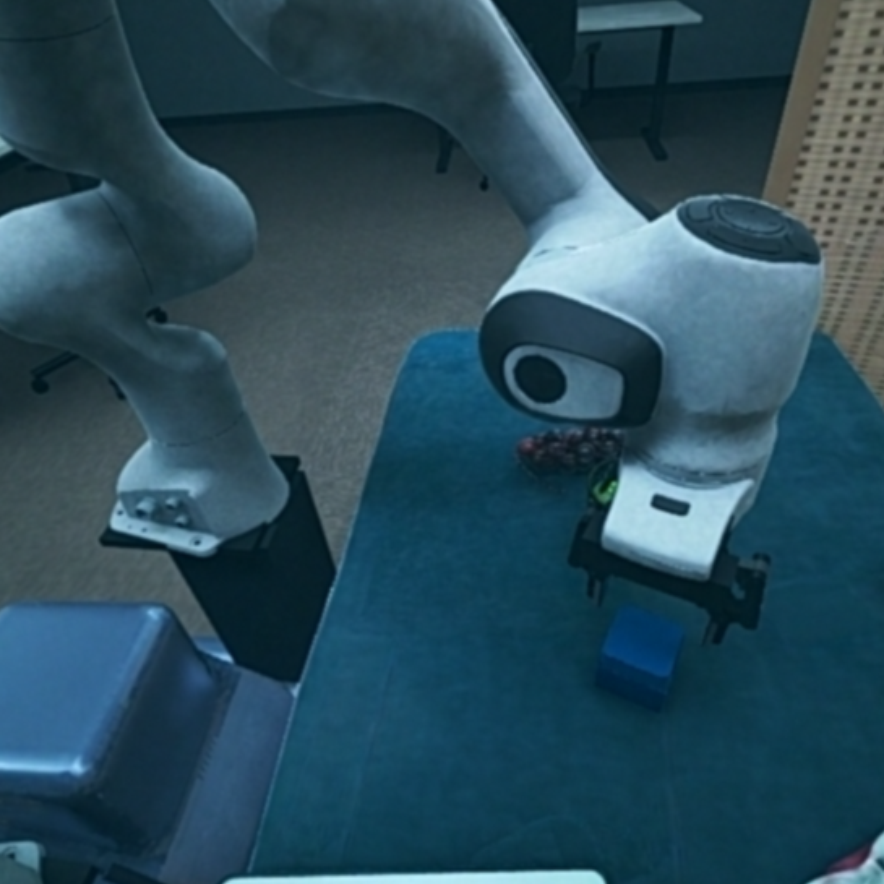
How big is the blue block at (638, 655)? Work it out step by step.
True size ~ 8.4 cm
Endpoints: (625, 698), (653, 613)
Size in pixels = sqrt((653 - 625)**2 + (698 - 613)**2) = 89 px
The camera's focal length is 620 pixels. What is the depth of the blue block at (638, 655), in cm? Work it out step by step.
Depth = focal length * true size / size in pixels = 620 * 8.4 / 89 = 58.5 cm
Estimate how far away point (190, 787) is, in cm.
69.2
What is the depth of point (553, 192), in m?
0.41
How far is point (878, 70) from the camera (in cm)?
79.0
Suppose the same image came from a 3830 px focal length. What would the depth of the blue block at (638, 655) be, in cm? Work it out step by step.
Depth = focal length * true size / size in pixels = 3830 * 8.4 / 89 = 361.5 cm
